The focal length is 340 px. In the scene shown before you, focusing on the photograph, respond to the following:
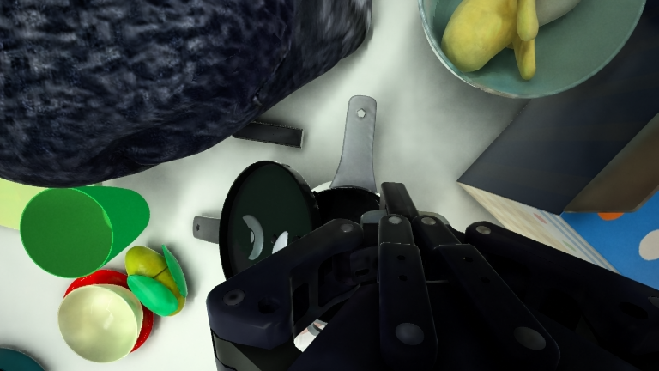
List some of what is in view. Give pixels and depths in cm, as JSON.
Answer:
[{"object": "toy corn", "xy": [153, 278], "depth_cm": 32.6}, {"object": "small cream bowl", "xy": [90, 310], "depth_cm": 35.5}, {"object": "green cup", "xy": [114, 221], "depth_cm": 27.8}]

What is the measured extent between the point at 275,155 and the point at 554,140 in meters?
0.24

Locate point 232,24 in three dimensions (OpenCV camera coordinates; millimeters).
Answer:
(-58, -96, 201)

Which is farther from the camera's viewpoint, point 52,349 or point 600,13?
point 52,349

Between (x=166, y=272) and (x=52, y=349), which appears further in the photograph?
(x=52, y=349)

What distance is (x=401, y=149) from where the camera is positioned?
342mm

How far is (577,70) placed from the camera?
257 mm

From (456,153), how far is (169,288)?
1.036 ft

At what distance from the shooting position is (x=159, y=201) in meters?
0.35

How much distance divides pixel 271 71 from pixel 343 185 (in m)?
0.10

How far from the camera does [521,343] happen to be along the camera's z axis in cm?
7.0

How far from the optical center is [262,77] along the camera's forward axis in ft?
0.74

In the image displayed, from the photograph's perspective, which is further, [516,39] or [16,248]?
[16,248]

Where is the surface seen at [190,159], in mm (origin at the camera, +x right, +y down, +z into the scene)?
(-144, -27, 346)

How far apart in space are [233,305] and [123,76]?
0.549 feet

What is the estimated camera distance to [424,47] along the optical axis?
0.33m

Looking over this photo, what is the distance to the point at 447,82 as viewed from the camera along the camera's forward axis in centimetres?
33.2

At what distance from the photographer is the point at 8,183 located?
34.3 centimetres
